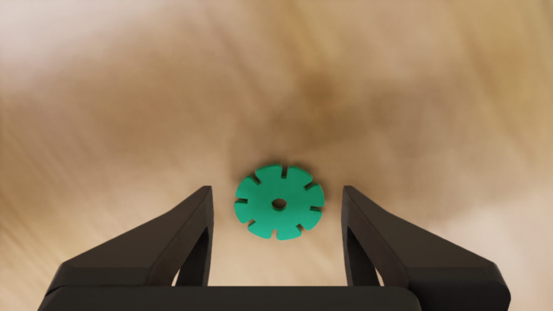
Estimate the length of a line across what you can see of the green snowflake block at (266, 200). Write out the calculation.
Actual size ≈ 3.0 cm
Edges: (238, 197), (319, 206)
Size in the image = √((319 − 238)² + (206 − 197)²) = 81 px
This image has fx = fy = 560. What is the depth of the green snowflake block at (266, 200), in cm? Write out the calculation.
Depth = focal length × actual size ÷ size in the image = 560 × 3.0 ÷ 81 = 20.7 cm
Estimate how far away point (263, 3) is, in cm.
16.9
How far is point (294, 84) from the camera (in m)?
0.182
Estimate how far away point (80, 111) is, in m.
0.187
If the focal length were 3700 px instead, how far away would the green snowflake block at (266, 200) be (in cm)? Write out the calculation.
Depth = focal length × actual size ÷ size in the image = 3700 × 3.0 ÷ 81 = 137.0 cm
